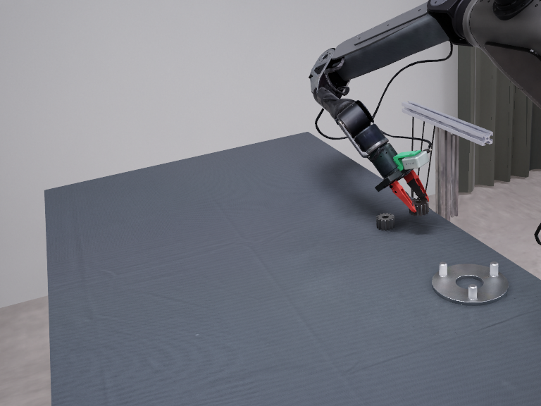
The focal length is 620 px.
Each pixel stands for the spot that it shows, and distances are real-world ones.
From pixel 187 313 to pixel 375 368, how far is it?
0.394 metres

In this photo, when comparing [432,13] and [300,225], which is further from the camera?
[300,225]

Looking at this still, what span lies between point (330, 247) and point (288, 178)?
45.2 cm

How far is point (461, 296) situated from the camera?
113.5 cm

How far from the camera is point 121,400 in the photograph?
0.996 m

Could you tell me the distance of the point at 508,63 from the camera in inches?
47.29

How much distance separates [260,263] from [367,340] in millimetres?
359

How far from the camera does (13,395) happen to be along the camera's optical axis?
8.084 feet

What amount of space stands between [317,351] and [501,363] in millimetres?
291

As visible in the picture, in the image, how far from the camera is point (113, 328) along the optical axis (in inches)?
46.86

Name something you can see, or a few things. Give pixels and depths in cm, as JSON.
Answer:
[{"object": "silver carrier plate", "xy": [494, 278], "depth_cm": 117.8}, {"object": "metal gear", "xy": [424, 206], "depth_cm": 134.6}]

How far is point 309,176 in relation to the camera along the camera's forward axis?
178.8 centimetres

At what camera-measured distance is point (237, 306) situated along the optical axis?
1.206 meters

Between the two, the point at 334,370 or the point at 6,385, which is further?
the point at 6,385

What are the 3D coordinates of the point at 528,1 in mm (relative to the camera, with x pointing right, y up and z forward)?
(445, 346, 1076)

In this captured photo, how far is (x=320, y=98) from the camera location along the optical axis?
150.7 cm

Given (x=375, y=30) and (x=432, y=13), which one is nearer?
(x=432, y=13)

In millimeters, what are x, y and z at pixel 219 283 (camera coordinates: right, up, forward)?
(-106, -167, 1295)
